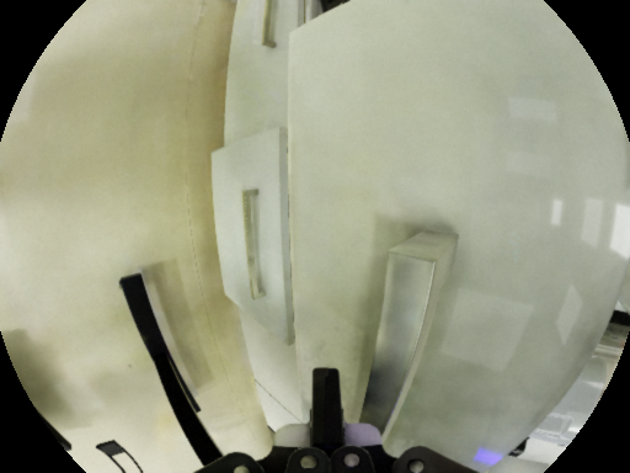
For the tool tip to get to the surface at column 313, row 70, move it one centimetre to the left, fourteen centimetres up and four centimetres forward.
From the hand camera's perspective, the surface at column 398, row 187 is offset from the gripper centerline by eight centimetres up.
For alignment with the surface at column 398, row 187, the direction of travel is right.
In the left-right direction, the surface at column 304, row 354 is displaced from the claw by one centimetre to the left.
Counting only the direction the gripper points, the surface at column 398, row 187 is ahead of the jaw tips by one centimetre.
